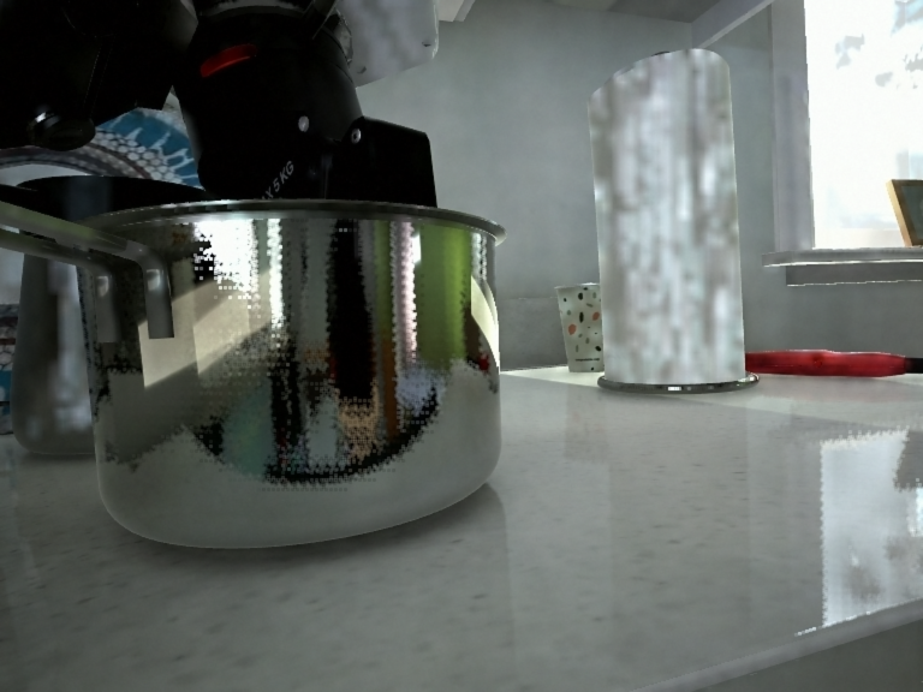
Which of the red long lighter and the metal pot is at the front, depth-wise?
the metal pot
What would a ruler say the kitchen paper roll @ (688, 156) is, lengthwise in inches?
11 in
